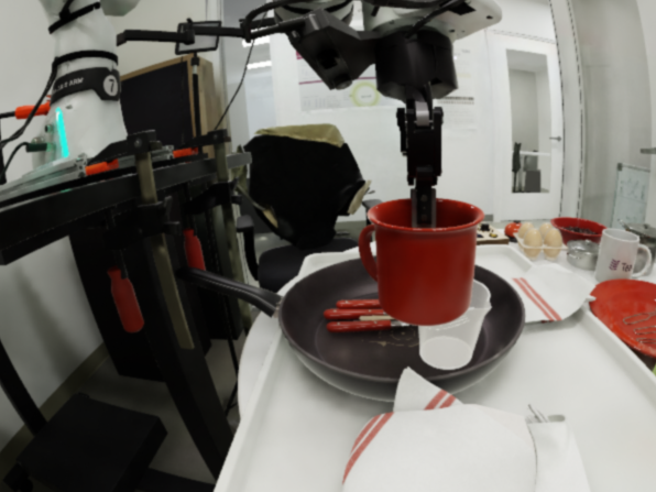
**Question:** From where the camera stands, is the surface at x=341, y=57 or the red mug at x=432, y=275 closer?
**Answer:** the red mug at x=432, y=275

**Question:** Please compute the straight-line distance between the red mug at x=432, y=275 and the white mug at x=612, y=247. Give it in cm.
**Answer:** 49 cm

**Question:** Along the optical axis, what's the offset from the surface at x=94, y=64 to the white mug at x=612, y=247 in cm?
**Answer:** 9 cm

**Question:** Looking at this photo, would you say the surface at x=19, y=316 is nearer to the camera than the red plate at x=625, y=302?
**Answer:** nope

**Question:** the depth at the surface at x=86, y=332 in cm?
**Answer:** 136 cm

